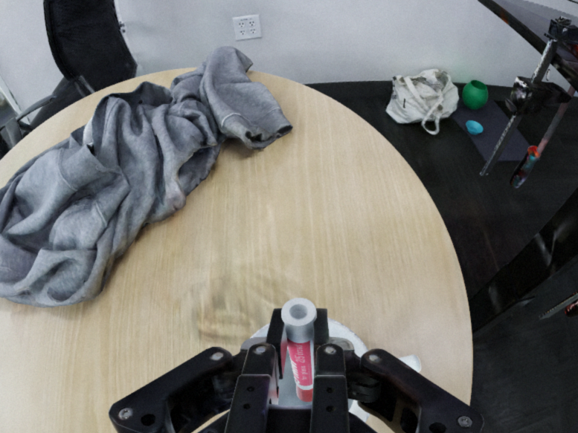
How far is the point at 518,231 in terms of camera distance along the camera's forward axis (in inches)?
44.79

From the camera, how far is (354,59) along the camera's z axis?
4.834 feet

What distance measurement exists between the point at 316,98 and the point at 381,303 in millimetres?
328

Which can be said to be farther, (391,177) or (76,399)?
(391,177)

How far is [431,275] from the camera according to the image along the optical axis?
0.313m

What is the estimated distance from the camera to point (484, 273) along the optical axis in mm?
1057

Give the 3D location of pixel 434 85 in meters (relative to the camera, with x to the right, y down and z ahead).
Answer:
(0.738, -0.694, 1.492)

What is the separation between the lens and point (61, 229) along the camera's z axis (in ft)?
1.008

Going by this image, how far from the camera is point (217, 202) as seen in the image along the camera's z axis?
1.270 feet

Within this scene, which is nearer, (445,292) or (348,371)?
(348,371)

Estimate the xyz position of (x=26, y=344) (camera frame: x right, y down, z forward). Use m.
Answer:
(-0.335, 0.152, 0.299)

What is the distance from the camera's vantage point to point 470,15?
3.975ft

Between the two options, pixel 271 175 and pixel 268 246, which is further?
pixel 271 175

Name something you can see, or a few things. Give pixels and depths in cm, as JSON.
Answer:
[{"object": "carrier bag", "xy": [423, 89], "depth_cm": 147.3}, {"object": "grey sweatshirt", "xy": [65, 191], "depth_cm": 30.7}, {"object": "green pot", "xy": [477, 100], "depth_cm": 147.7}]

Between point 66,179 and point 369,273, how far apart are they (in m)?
0.339

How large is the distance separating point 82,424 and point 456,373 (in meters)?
0.385

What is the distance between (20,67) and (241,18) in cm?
122.7

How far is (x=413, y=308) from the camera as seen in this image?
0.969 feet
